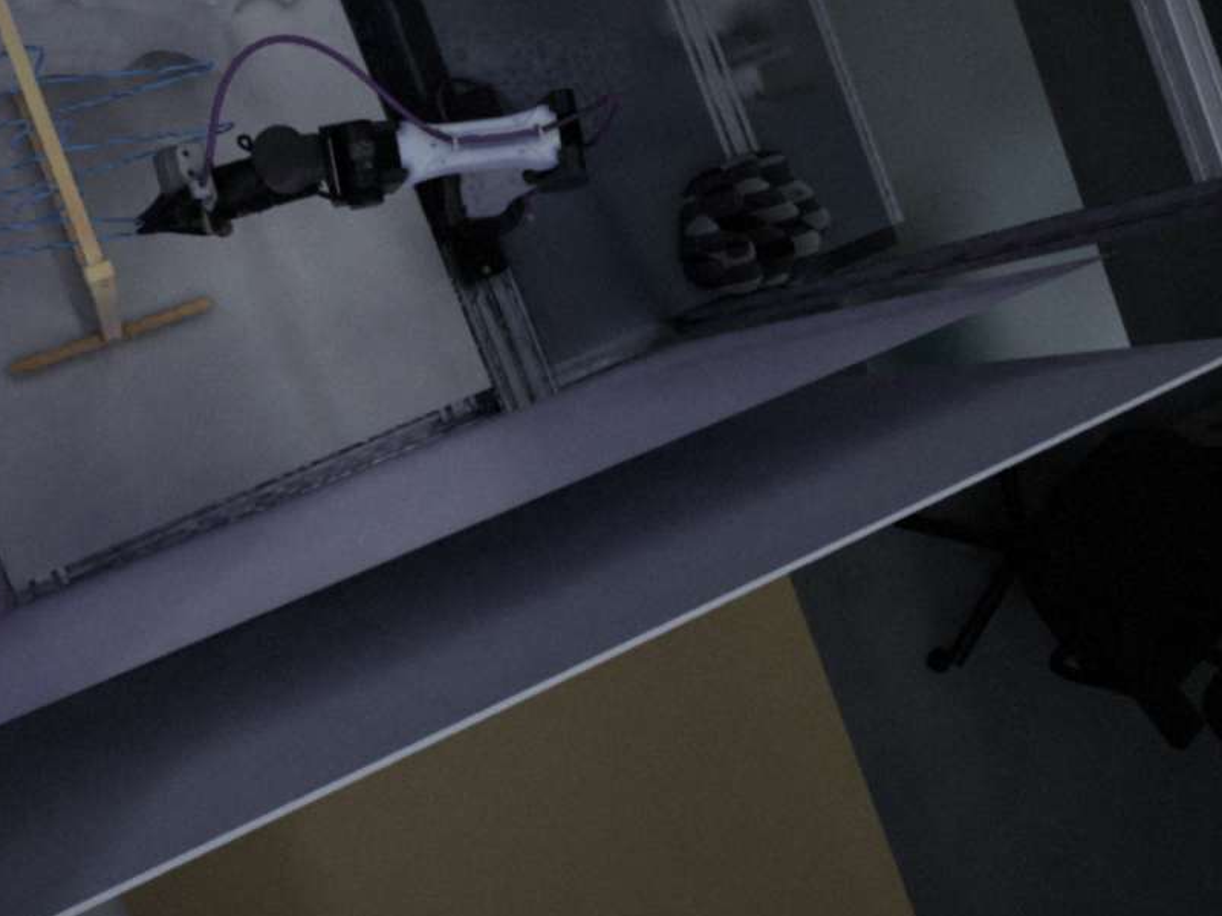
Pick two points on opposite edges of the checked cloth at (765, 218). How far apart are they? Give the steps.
True size: about 21.8 cm
Opposite edges: (679, 242), (820, 204)
Size in the image = sqrt((820 - 679)^2 + (242 - 204)^2) = 146 px
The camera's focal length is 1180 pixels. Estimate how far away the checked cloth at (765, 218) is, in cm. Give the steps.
Depth = focal length * true size / size in the image = 1180 * 21.8 / 146 = 176.2 cm
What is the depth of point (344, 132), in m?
1.218
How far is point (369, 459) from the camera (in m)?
1.749
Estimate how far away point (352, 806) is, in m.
1.681
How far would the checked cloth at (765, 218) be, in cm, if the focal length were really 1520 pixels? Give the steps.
Depth = focal length * true size / size in the image = 1520 * 21.8 / 146 = 227.0 cm
